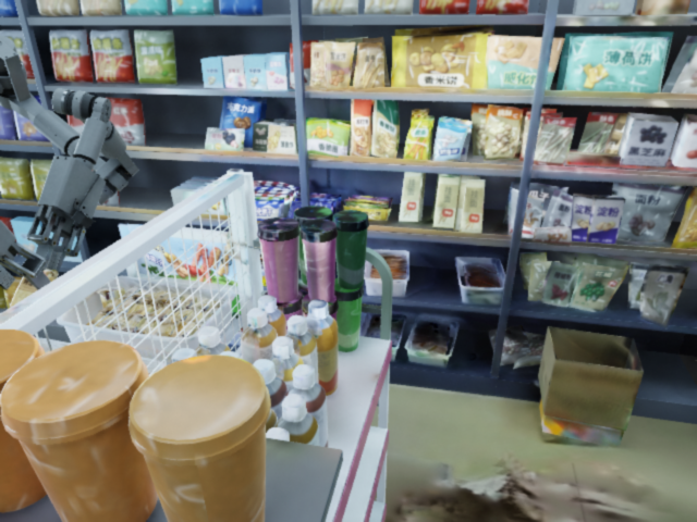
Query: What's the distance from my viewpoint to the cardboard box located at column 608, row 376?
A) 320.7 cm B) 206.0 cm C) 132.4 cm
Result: B) 206.0 cm
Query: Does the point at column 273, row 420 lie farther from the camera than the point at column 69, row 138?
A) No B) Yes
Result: A) No
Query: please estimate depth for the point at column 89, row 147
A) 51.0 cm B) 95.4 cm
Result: B) 95.4 cm
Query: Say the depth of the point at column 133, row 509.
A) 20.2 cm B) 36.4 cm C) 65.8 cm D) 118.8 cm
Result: B) 36.4 cm
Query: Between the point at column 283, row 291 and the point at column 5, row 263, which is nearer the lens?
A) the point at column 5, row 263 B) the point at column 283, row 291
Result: A) the point at column 5, row 263
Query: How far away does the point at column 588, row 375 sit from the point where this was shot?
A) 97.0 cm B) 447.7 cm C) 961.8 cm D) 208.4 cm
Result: D) 208.4 cm
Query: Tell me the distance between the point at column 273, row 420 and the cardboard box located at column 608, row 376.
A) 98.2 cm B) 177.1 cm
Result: B) 177.1 cm
